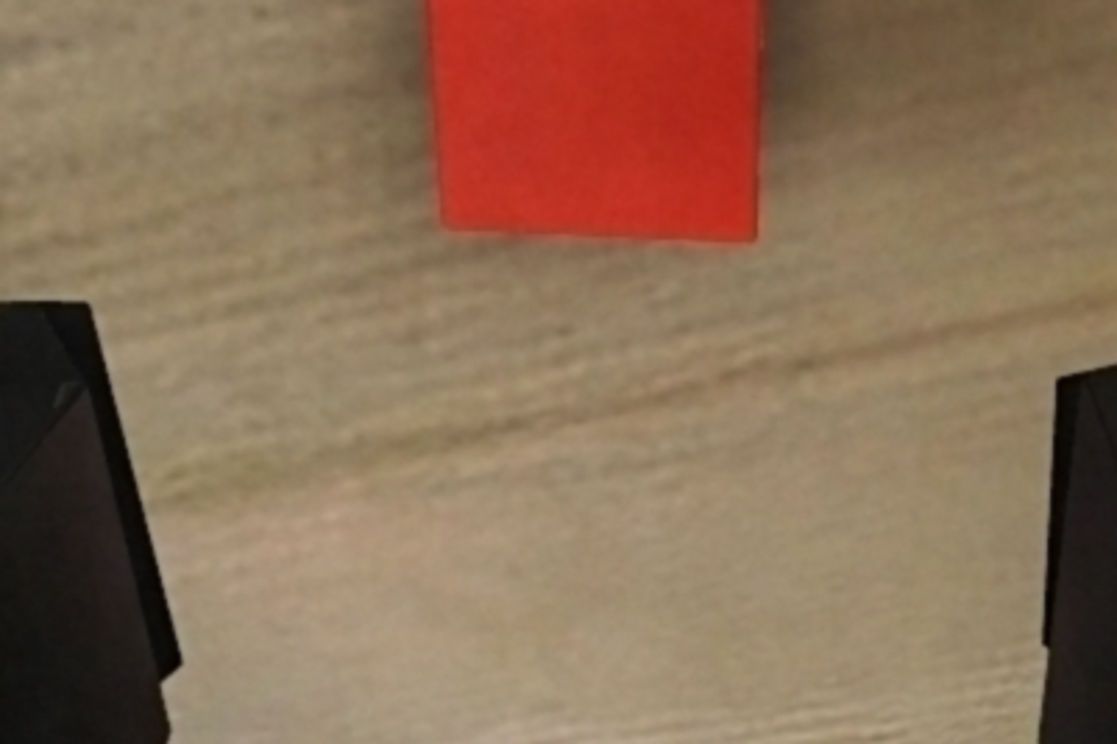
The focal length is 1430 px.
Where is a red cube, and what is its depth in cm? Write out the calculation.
Position in the image: (622, 90)
Edge pixels: (429, 50), (759, 50)
Size in pixels = 759 - 429 = 330 px
Actual size ≈ 2.8 cm
Distance = focal length · actual size / size in pixels = 1430 · 2.8 / 330 = 12.1 cm
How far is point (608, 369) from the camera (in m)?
0.172
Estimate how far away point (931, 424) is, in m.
0.176
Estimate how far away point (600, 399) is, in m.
0.174
